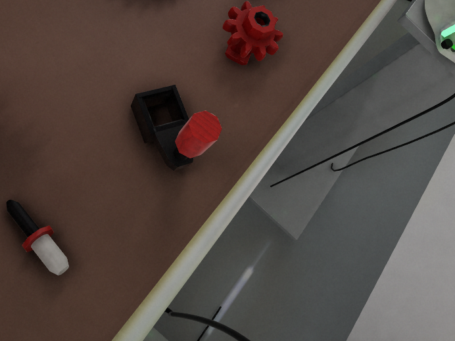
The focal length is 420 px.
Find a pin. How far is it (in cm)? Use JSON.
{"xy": [50, 260], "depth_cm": 28.9}
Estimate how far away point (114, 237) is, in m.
0.329
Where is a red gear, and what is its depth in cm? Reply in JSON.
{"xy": [261, 25], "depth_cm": 37.0}
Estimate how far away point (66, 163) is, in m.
0.333
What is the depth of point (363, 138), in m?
0.950
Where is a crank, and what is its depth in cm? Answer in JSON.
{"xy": [172, 145], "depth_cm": 33.9}
